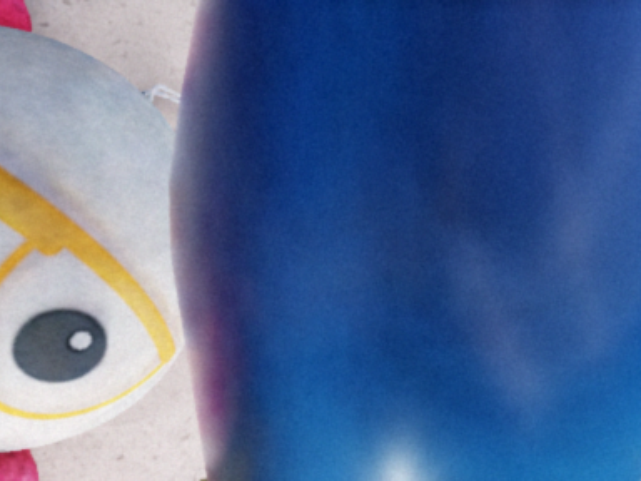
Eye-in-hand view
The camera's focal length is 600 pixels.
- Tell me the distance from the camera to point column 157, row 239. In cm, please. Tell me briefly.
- Estimated at 16.1 cm.
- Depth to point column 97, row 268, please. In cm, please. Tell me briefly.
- Around 15.0 cm.
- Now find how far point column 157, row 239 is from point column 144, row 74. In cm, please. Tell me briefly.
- ~9.0 cm
